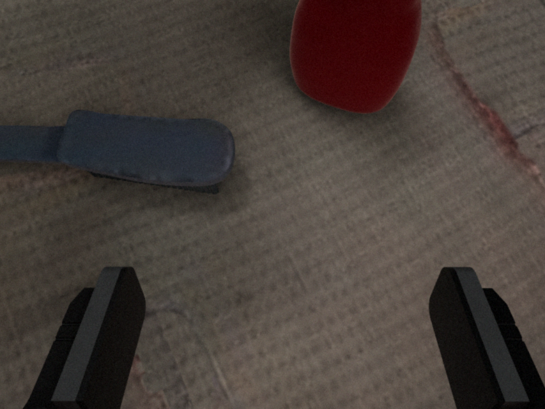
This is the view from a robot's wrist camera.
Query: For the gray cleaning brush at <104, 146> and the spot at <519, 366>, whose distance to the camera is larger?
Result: The gray cleaning brush at <104, 146> is further.
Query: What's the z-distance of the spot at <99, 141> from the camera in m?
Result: 0.258m or so.
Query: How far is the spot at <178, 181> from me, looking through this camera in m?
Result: The spot at <178, 181> sits about 0.249m away.
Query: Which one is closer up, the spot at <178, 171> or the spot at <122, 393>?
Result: The spot at <122, 393>.
